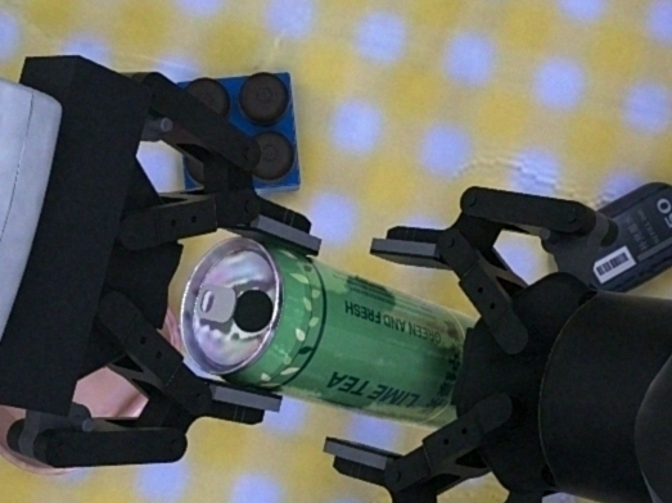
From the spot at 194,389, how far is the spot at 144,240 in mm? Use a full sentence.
The real-world distance between the spot at 194,389 and the spot at 144,240 is approximately 63 mm.

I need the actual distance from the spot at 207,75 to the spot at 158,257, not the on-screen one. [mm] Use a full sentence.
The real-world distance between the spot at 207,75 and the spot at 158,257 is approximately 297 mm.

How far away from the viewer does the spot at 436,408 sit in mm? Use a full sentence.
The camera depth at the spot at 436,408 is 510 mm.

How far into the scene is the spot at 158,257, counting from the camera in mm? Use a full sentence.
The camera's distance to the spot at 158,257 comes out to 406 mm.

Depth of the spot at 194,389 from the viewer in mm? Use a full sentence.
The spot at 194,389 lies at roughly 422 mm from the camera.

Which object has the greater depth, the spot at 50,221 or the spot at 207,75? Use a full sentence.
Measured from the camera, the farther of the spot at 50,221 and the spot at 207,75 is the spot at 207,75.

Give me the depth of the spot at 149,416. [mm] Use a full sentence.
The distance between the lens and the spot at 149,416 is 425 mm.

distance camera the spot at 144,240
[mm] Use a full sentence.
The camera sees the spot at 144,240 at a depth of 390 mm.

